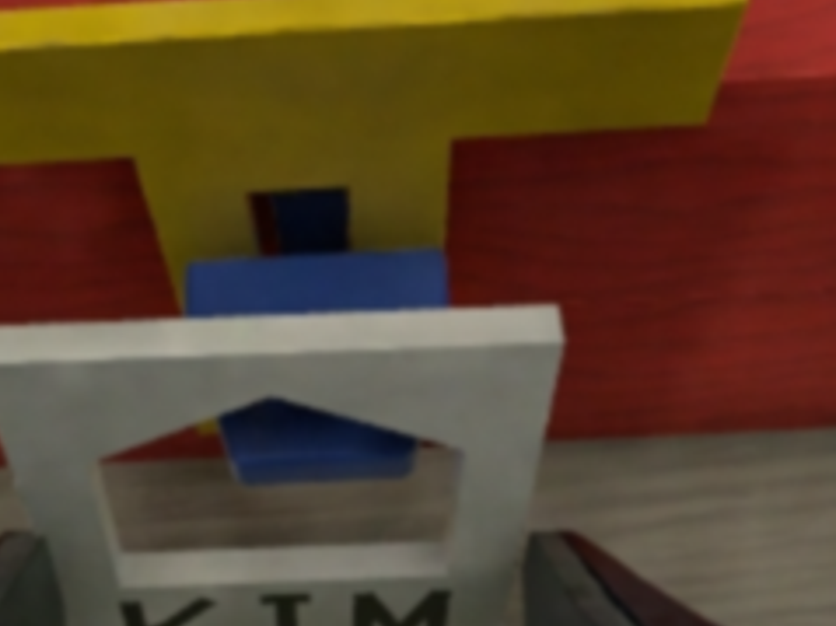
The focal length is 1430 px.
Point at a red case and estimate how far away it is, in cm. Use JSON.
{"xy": [519, 54], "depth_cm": 11.3}
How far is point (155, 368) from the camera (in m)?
0.116
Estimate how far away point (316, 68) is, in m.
0.114
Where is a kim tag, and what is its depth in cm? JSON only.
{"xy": [271, 613], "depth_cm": 15.4}
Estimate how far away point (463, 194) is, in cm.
14.4
